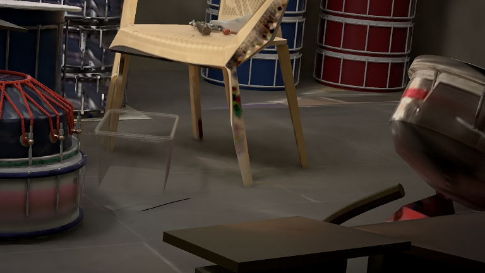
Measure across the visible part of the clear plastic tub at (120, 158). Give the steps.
Actual size ~ 21.3 cm
Edge pixels: (97, 148), (171, 155)
Size in pixels = sqrt((171 - 97)**2 + (155 - 148)**2) = 74 px
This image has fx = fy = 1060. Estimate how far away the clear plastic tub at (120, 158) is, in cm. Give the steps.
Distance from the camera = focal length * actual size / size in pixels = 1060 * 21.3 / 74 = 305.1 cm
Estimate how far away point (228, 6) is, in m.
3.513
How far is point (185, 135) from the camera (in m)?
3.693
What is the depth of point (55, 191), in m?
2.423
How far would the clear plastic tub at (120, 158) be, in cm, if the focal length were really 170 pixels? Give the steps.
Distance from the camera = focal length * actual size / size in pixels = 170 * 21.3 / 74 = 48.9 cm
